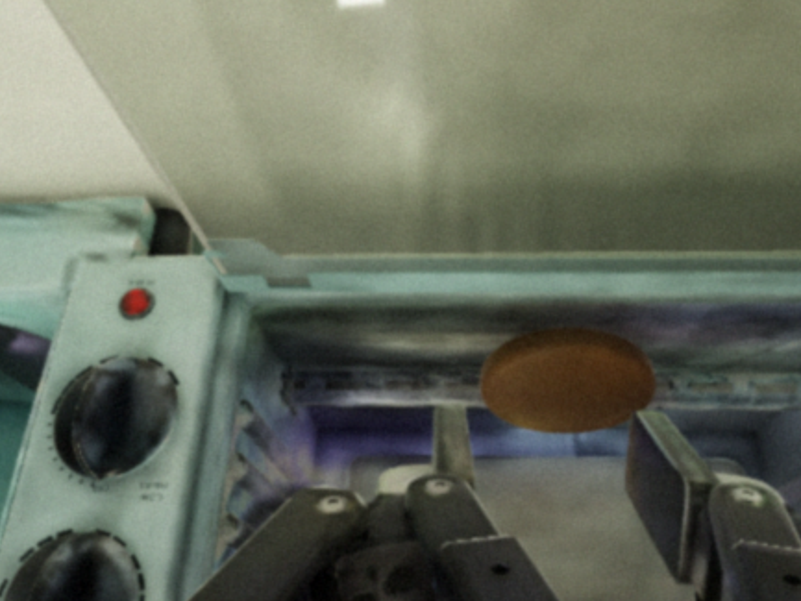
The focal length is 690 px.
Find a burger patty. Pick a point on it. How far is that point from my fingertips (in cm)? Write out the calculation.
Where the fingertips would meet: at (542, 441), depth ≈ 16.9 cm
Burger patty: at (517, 381), depth ≈ 26.8 cm
Forward = object depth − fingertip depth = 26.8 − 16.9 = 9.9 cm
Right of the fingertips ≈ 1.0 cm
Down from the fingertips ≈ -0.3 cm
Total distance = √(forward² + right² + down²) = √(9.9² + 1.0² + (-0.3)²) = 10.0 cm
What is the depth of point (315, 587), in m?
0.12
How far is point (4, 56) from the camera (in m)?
0.20
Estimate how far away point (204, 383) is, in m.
0.23
